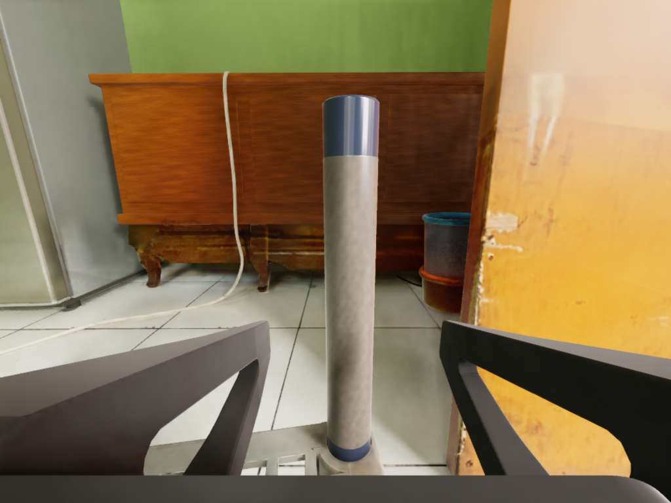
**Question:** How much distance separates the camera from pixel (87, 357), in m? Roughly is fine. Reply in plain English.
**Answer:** From where the picture was taken, pixel (87, 357) is about 0.66 m away.

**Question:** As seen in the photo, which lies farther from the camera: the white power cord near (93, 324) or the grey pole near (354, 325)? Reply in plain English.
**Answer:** In terms of distance to the camera, between the white power cord near (93, 324) and the grey pole near (354, 325) the larger belongs to the white power cord.

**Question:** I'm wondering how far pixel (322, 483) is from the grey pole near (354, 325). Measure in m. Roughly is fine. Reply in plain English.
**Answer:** The 3D distance between the grey pole near (354, 325) and pixel (322, 483) comes to 0.11 m.

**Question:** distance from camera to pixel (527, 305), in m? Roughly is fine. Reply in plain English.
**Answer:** Pixel (527, 305) sits 0.31 m from the camera.

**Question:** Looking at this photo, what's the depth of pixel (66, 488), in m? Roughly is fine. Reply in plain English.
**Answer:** From the lens, pixel (66, 488) is about 0.02 m away.

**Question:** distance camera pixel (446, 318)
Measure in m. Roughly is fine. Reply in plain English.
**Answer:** Pixel (446, 318) appears at a camera distance of 0.84 m.

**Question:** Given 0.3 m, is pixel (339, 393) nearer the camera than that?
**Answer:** yes

